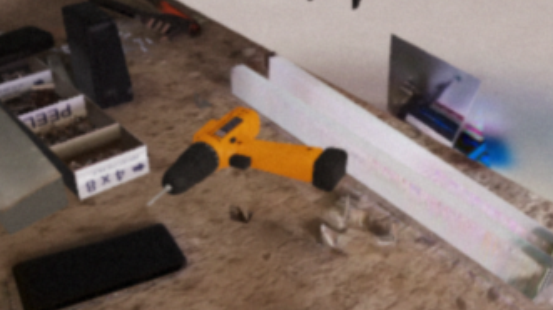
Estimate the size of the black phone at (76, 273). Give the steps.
Actual size ≈ 16.6 cm
Edge pixels: (18, 292), (175, 242)
Apparent size = √((175 - 18)² + (292 - 242)²) = 165 px
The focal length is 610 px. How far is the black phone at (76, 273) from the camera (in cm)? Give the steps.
Depth = focal length × actual size / apparent size = 610 × 16.6 / 165 = 61.4 cm
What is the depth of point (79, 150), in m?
0.798
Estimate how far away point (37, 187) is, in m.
0.706
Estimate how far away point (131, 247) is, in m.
0.672
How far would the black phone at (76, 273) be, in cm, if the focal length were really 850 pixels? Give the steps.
Depth = focal length × actual size / apparent size = 850 × 16.6 / 165 = 85.5 cm
